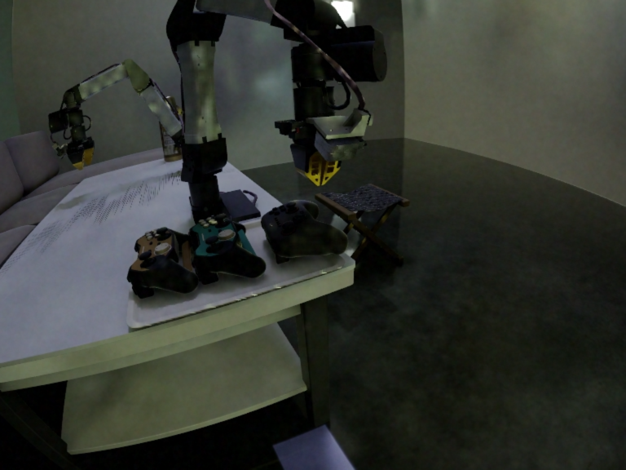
estimated depth of the stool at <356, 202>	119.0 cm.
estimated depth of the spot at <86, 146>	83.1 cm.
estimated depth of the teal black game controller at <224, 250>	36.0 cm.
estimated depth of the spot at <145, 402>	50.8 cm.
estimated depth of the dark grey controller at <290, 224>	39.1 cm.
estimated depth of the spot at <458, 195>	205.7 cm.
closer to camera (the spot at <329, 343> vs the spot at <500, 390>)	The spot at <500, 390>.
depth at the spot at <92, 263>	43.7 cm.
